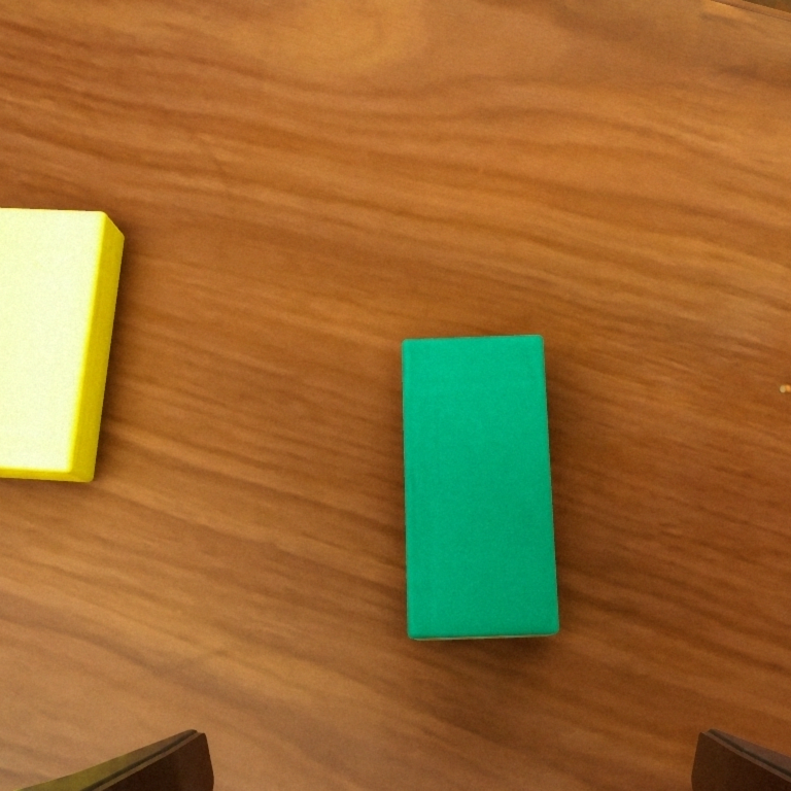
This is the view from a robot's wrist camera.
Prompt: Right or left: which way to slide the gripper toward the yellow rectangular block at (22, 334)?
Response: Left

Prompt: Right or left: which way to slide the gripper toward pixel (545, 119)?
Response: Right

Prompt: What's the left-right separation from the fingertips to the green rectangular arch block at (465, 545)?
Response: Right 3 mm

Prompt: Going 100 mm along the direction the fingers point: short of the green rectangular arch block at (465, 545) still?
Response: No

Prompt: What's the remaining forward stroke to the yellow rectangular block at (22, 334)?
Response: 98 mm

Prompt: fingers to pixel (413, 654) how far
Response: 71 mm

